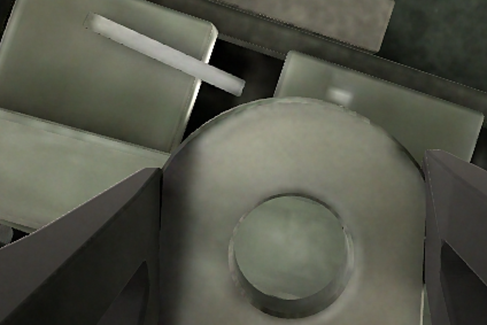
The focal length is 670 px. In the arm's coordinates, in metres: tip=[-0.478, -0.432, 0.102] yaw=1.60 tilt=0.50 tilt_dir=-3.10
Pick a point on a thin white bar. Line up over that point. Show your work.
Thin white bar: pixel (180, 61)
Going straight down, the gripper lands at: (289, 168)
Gap right in the image ≈ -0.023 m
Gap up in the image ≈ 0.023 m
Image right, in the arm's axes = (cos(yaw), sin(yaw)) = (cos(1.60), sin(1.60)) = (-0.029, 1.000)
Image up, in the arm's axes = (-sin(yaw), cos(yaw)) = (-1.000, -0.029)
Move = gap right * image right + gap up * image up = -0.023 * (-0.029, 1.000) + 0.023 * (-1.000, -0.029) = (-0.022, -0.024) m
Goal = tip + move = (-0.478, -0.432) + (-0.022, -0.024) = (-0.500, -0.456) m
Distance to move = sqrt((-0.022)^2 + (-0.024)^2) = 0.033 m
Lined up already (within 0.02 m)? 0.033 >= 0.02, so no
